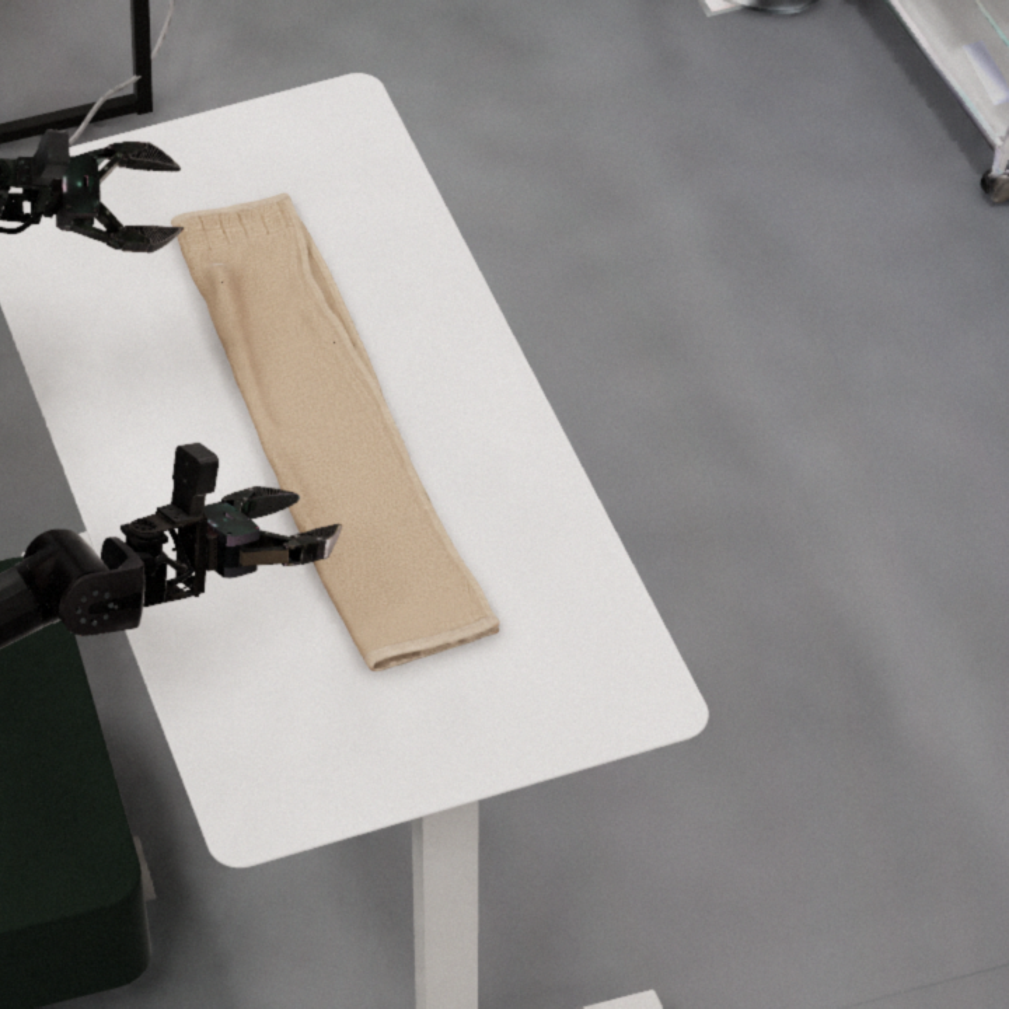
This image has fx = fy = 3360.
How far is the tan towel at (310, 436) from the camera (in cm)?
437.8
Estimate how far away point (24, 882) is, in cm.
434.7
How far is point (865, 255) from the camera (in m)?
5.412
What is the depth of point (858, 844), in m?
4.672
